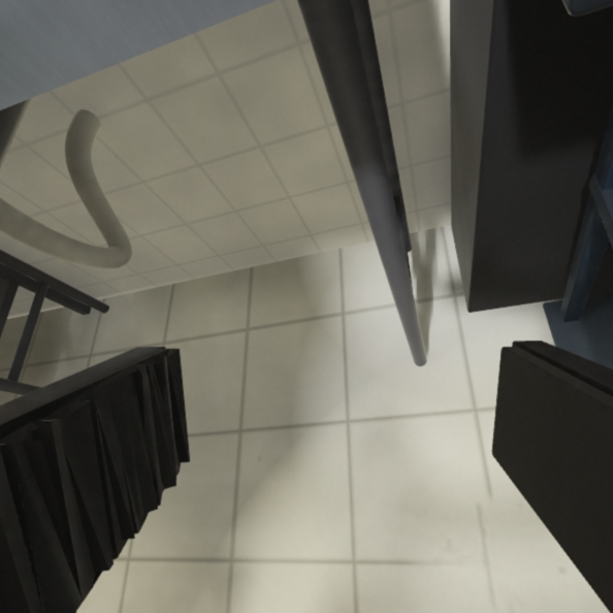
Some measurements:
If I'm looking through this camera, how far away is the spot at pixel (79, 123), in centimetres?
75.9 cm
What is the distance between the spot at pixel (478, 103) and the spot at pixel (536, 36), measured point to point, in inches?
4.0 in
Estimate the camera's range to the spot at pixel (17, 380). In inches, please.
42.4 in
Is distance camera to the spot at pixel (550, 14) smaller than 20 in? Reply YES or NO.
YES
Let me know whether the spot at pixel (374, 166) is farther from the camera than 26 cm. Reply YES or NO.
YES
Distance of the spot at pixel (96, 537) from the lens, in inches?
2.1 in
